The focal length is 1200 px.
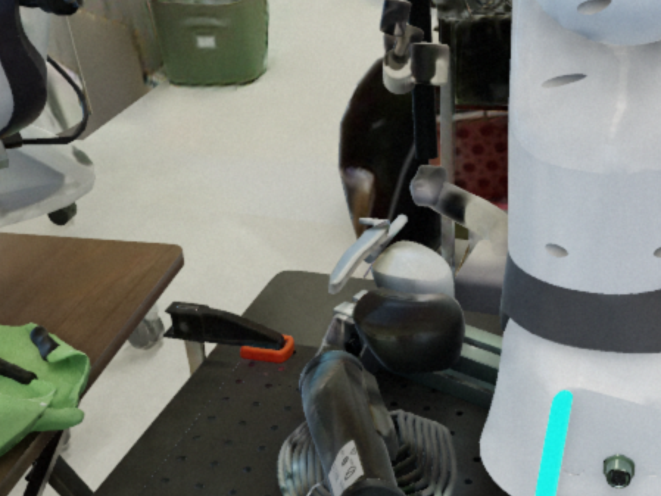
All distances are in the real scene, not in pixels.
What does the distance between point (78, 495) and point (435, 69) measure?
71.1cm

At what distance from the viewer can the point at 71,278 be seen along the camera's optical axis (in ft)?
3.728

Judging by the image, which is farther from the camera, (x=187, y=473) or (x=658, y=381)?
(x=187, y=473)

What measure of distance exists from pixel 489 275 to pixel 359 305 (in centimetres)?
18.2

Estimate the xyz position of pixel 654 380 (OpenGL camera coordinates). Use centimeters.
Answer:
(17.2, -7.0, -63.3)

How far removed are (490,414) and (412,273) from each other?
0.192 m

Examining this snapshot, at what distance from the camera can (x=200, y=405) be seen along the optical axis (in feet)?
3.039

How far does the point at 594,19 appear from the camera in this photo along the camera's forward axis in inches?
19.63

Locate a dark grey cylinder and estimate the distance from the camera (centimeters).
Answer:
(342,459), 75.6 centimeters

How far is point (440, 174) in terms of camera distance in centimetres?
118.5

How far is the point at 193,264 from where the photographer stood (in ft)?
8.777

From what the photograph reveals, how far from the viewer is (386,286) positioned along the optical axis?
89.9 cm

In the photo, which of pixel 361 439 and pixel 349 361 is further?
pixel 349 361

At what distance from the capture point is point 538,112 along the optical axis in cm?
61.6

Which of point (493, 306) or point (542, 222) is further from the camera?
point (493, 306)

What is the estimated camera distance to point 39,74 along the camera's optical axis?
0.787 meters

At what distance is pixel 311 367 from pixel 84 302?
31.5 centimetres

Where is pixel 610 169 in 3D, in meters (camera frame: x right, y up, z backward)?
(0.139, 0.039, -0.593)
